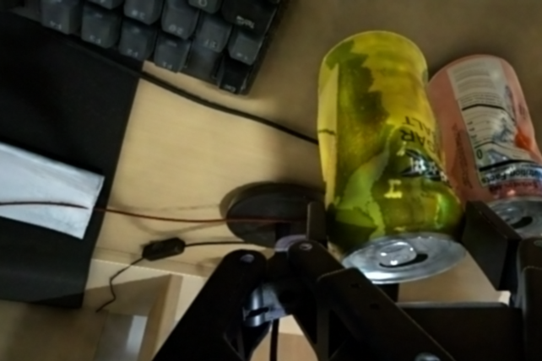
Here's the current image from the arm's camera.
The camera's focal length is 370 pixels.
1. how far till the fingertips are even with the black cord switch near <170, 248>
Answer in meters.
About 0.247 m, forward only.
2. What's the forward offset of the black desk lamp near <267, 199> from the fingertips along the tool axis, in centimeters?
18.7 cm along the approach axis.
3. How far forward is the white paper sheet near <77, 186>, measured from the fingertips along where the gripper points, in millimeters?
181 mm along the approach axis.
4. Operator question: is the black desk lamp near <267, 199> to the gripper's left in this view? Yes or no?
Yes
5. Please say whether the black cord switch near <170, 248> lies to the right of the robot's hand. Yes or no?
No
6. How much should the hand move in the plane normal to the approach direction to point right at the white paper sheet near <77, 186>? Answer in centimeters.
In the tool frame, pointing the fingers straight at the white paper sheet near <77, 186> calls for a shift of 27.3 cm left and 5.6 cm down.
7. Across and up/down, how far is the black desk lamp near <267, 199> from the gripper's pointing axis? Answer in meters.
The sideways and vertical offset from the gripper's axis to the black desk lamp near <267, 199> is 0.085 m left and 0.071 m down.
